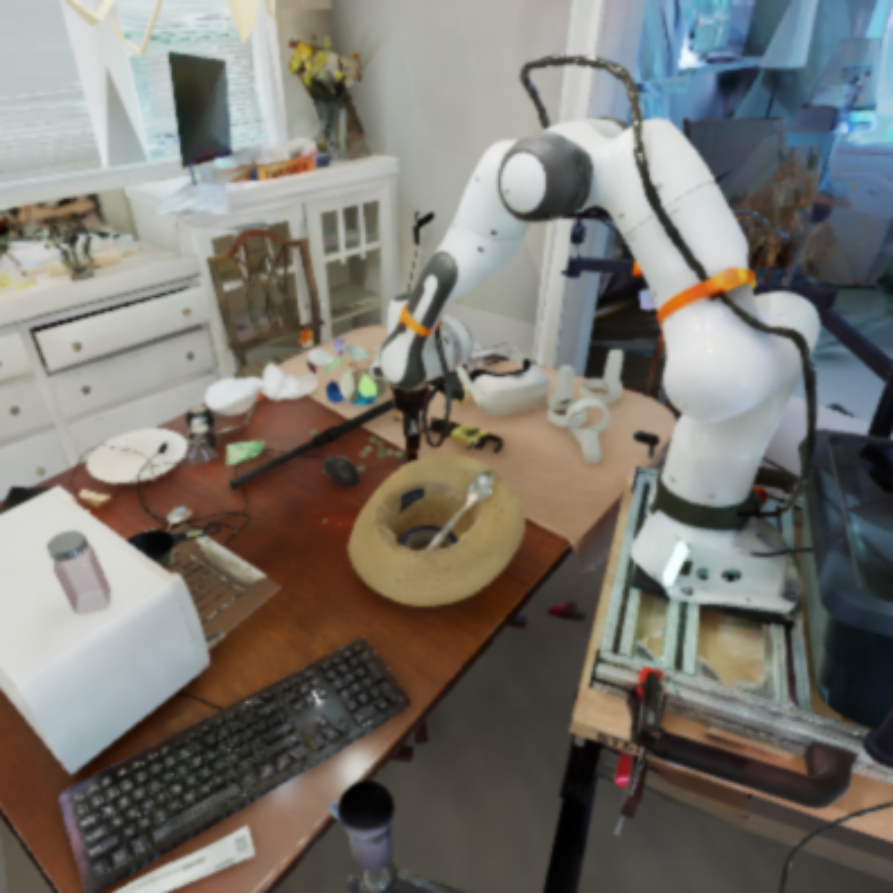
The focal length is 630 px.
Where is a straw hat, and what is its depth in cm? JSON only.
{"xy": [440, 576], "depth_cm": 101.0}
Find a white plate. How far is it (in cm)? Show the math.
Location: (109, 472)
Edges: (88, 466), (186, 447)
Apparent size = sqrt((186 - 88)^2 + (466 - 447)^2) = 100 px
Real size ≈ 21.6 cm
Distance = focal length * real size / apparent size = 630 * 21.6 / 100 = 136.1 cm
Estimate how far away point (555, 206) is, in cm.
77.4
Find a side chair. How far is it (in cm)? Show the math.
Location: (260, 339)
Edges: (219, 311), (317, 287)
Apparent size = sqrt((317 - 219)^2 + (311 - 287)^2) = 101 px
Real size ≈ 44.6 cm
Distance = focal length * real size / apparent size = 630 * 44.6 / 101 = 278.2 cm
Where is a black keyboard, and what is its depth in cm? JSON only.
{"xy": [235, 761], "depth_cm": 82.8}
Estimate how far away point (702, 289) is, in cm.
70.6
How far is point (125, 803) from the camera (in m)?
0.786
